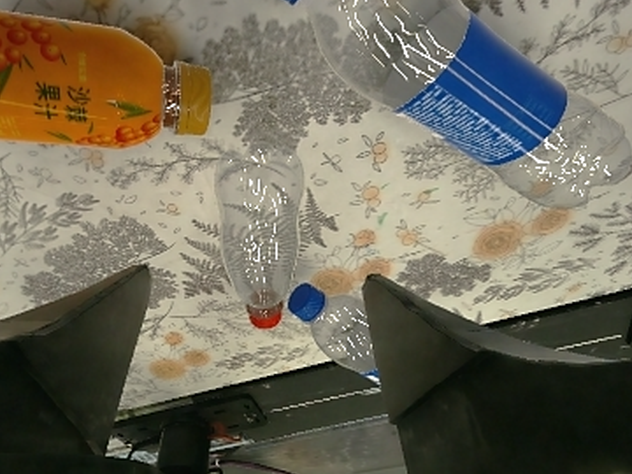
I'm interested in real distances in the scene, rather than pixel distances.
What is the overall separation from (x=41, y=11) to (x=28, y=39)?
6.3 cm

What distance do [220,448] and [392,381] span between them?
49.9 cm

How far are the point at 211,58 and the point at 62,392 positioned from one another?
0.21 m

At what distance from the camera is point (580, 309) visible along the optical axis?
418 mm

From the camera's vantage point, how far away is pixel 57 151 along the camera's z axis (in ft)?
0.82

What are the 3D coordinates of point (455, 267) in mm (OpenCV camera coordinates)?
(123, 28, 368)

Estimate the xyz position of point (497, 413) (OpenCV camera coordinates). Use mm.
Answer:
(34, 34, 78)

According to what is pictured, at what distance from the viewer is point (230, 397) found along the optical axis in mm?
446

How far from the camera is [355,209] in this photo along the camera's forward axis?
0.32m

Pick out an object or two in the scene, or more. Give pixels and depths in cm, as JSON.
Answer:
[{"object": "clear plastic bottle", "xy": [258, 262], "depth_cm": 25.5}]

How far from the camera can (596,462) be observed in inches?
2.25

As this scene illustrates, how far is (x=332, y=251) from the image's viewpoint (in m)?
0.34

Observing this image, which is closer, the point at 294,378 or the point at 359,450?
the point at 294,378

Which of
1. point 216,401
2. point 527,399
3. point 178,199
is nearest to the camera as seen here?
point 527,399

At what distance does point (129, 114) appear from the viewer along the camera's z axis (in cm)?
18.7

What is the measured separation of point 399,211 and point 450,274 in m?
0.09

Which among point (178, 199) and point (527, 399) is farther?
point (178, 199)

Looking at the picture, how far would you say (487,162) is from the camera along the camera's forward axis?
0.25 metres
